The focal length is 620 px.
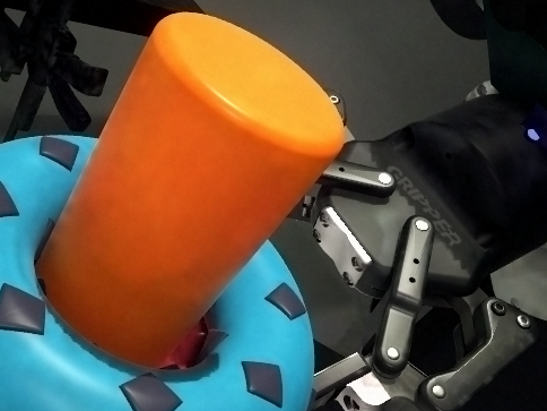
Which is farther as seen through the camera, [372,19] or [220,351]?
[372,19]

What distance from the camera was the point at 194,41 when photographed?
0.345 feet

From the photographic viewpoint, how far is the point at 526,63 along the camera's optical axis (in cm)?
26.8

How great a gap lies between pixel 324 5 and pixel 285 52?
6.42 inches

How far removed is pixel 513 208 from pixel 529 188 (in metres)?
0.012

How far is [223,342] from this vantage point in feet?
0.455

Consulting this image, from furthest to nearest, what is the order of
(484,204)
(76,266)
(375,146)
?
(375,146) → (484,204) → (76,266)

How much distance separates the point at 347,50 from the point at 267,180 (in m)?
1.656

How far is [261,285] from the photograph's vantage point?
0.150 metres

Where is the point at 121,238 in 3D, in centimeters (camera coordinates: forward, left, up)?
(11.1, 2.8, -0.6)

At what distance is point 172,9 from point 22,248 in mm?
587

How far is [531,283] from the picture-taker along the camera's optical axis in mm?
327

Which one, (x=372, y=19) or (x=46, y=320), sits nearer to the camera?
(x=46, y=320)

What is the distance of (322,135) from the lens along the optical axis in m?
0.107

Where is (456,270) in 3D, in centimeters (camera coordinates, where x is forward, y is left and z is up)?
(24.9, -7.1, -2.5)

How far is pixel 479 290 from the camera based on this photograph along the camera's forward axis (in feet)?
0.831

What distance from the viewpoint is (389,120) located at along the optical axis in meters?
1.783
